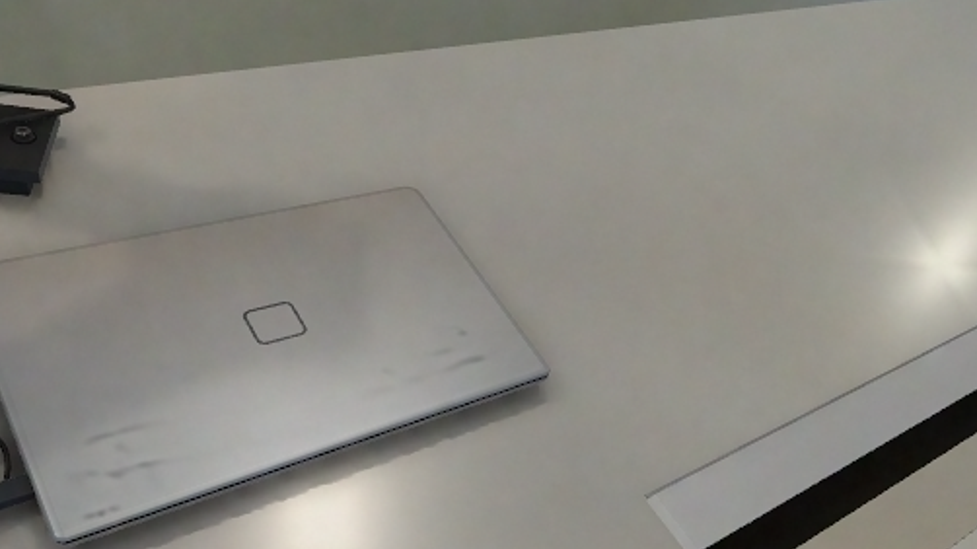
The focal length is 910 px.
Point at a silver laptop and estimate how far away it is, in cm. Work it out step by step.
Position in the image: (339, 310)
Endpoints: (4, 412), (464, 251)
Apparent span = sqrt((464 - 4)**2 + (412 - 251)**2) = 487 px
Actual span ~ 32.5 cm
Distance = focal length * actual span / apparent span = 910 * 32.5 / 487 = 60.7 cm
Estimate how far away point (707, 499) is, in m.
0.66
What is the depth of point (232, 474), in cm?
54.1
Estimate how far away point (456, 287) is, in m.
0.70
